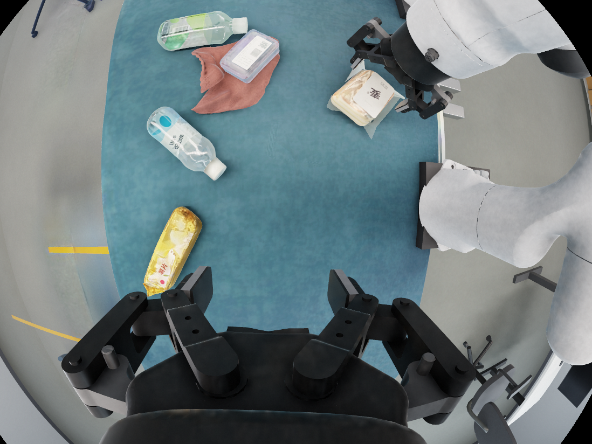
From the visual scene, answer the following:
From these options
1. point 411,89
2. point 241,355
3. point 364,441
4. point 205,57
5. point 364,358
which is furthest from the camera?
point 364,358

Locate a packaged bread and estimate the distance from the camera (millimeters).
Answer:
(371, 91), 328 millimeters

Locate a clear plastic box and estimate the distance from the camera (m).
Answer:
[256, 50], 0.309 m

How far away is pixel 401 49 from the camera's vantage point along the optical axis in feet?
0.587

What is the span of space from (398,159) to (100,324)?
1.533 ft

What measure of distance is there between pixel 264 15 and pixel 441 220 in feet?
1.625

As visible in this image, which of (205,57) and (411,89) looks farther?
(205,57)

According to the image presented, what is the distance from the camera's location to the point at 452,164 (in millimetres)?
399

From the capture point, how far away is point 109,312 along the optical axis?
0.073m

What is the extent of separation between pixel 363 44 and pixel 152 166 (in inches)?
15.34

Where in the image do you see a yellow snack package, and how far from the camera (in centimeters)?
[184, 237], 36.8 centimeters

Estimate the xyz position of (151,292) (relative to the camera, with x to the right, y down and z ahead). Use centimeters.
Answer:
(-27.4, 13.3, 38.3)

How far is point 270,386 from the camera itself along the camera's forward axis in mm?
54

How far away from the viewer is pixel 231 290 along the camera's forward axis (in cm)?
42.8

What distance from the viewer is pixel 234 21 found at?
29.2 cm

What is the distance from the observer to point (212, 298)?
1.402 ft

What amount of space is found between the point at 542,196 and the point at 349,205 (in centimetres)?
31.4

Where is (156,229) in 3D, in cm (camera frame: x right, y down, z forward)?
(-25.8, 1.1, 39.0)

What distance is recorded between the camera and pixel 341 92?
33.8 cm

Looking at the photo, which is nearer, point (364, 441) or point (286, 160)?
point (364, 441)
